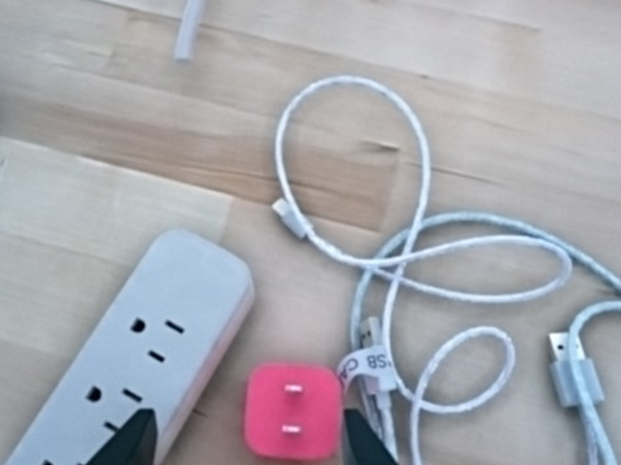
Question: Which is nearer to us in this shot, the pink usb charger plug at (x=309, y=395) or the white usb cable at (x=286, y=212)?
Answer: That would be the pink usb charger plug.

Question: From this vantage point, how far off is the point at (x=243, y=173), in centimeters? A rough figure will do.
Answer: It's roughly 26 cm from the lens.

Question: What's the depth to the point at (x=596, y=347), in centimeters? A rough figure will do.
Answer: It's about 24 cm away.

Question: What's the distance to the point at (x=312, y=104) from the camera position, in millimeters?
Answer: About 274 mm.

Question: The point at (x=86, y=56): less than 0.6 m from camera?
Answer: yes

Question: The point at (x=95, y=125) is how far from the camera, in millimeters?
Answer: Depth: 263 mm.

